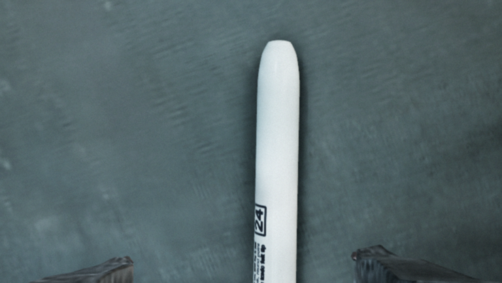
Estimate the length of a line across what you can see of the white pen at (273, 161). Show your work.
True size ≈ 1.1 cm
Edges: (255, 161), (297, 162)
Apparent size = √((297 - 255)² + (162 - 161)²) = 42 px
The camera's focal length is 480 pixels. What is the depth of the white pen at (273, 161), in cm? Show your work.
Depth = focal length · true size / apparent size = 480 · 1.1 / 42 = 12.6 cm
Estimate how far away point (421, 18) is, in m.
0.134
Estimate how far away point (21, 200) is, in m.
0.138
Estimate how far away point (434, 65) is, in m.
0.135
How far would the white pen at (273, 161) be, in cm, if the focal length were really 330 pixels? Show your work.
Depth = focal length · true size / apparent size = 330 · 1.1 / 42 = 8.6 cm
